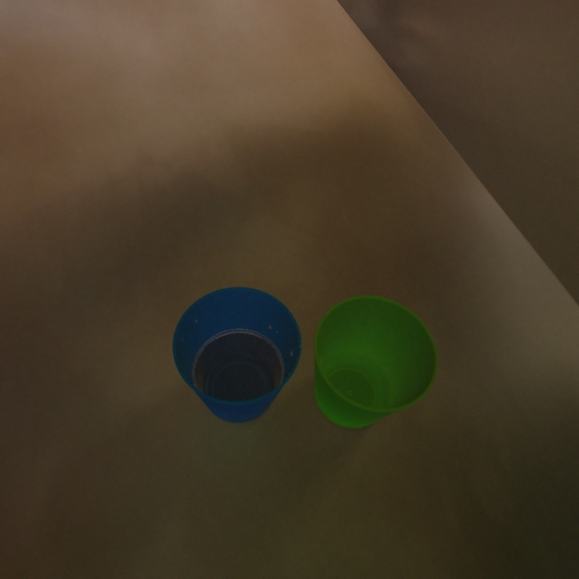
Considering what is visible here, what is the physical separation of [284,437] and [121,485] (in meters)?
0.111

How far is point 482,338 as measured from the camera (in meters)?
0.372

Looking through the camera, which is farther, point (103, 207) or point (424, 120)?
point (424, 120)

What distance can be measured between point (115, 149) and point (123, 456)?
0.299 meters

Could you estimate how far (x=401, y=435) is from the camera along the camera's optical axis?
1.065 feet

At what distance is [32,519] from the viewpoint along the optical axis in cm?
27.8

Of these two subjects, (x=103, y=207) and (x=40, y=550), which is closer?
(x=40, y=550)

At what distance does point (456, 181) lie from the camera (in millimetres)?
468

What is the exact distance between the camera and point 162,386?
329 millimetres

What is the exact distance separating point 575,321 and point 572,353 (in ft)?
0.107

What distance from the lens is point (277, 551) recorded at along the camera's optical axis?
0.280 m

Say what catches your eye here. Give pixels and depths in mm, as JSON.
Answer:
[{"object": "blue plastic cup", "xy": [254, 344], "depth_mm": 314}, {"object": "green plastic cup", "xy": [372, 376], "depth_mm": 346}]

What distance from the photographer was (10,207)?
1.315 ft

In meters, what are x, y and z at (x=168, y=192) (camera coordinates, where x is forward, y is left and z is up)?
(0.426, 0.114, 0.092)

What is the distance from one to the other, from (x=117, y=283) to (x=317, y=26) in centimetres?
45.3

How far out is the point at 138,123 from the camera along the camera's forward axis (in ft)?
1.549

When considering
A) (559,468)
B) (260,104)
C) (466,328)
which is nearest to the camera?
(559,468)

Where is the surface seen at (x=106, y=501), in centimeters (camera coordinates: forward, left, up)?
(28.6, 11.6, -13.5)
